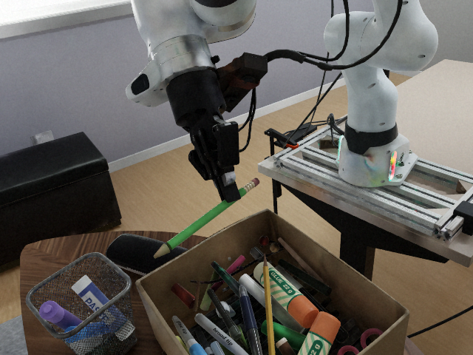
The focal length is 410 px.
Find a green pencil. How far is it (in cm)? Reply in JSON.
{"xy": [184, 232], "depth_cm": 51.9}
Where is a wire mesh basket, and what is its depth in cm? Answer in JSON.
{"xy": [128, 342], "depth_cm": 52.2}
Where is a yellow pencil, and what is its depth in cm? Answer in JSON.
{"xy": [267, 294], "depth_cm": 47.9}
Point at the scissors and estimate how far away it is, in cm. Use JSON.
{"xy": [365, 333], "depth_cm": 43.6}
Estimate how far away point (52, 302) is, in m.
0.410
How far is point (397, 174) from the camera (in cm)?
102.7
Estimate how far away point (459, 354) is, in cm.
147.2
